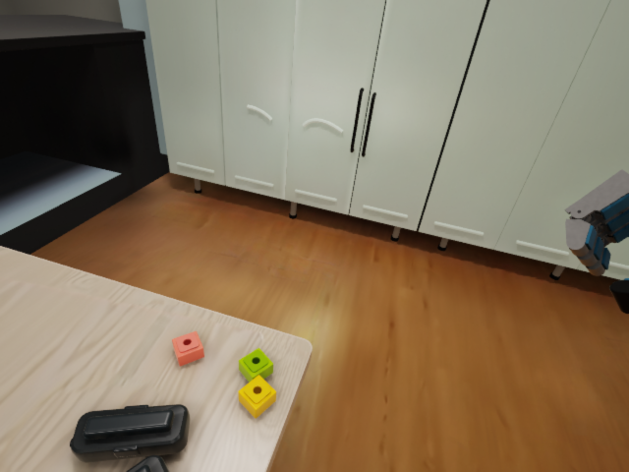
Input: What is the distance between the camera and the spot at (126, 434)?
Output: About 345 mm.
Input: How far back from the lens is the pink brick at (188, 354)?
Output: About 444 mm.
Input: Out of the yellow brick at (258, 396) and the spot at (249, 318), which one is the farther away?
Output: The spot at (249, 318).
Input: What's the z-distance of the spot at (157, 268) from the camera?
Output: About 1696 mm.
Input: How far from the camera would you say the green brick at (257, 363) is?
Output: About 441 mm.
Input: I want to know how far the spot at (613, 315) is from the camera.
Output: About 1738 mm.
